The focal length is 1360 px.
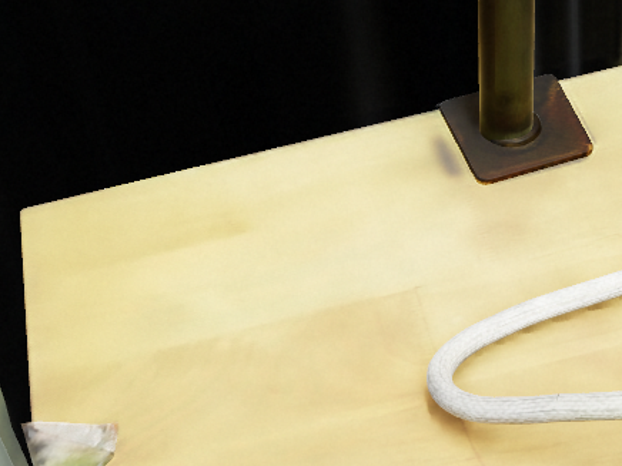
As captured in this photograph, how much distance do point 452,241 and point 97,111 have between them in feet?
1.173

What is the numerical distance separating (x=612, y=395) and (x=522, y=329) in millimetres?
108

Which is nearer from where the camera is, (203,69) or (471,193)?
(471,193)

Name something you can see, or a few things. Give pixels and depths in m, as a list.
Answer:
- white rope (522, 413): 0.664 m

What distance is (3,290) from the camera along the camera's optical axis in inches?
42.36

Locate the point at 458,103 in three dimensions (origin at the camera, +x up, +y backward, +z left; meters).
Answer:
(0.085, -0.886, -0.097)

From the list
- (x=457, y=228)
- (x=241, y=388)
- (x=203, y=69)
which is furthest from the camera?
(x=203, y=69)

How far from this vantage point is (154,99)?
1042 millimetres

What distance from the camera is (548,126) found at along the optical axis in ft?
2.814

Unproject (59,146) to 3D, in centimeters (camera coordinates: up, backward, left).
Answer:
(6.9, -107.0, 19.9)

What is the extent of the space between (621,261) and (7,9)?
0.479 meters

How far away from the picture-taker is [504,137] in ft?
2.780

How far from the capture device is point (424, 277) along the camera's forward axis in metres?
0.786

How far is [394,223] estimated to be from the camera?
0.821 m

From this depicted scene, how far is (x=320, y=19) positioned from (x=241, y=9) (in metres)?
0.064

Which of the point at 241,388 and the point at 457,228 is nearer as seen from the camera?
the point at 241,388

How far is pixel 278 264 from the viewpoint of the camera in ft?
2.657

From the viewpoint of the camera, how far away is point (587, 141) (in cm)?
84.2
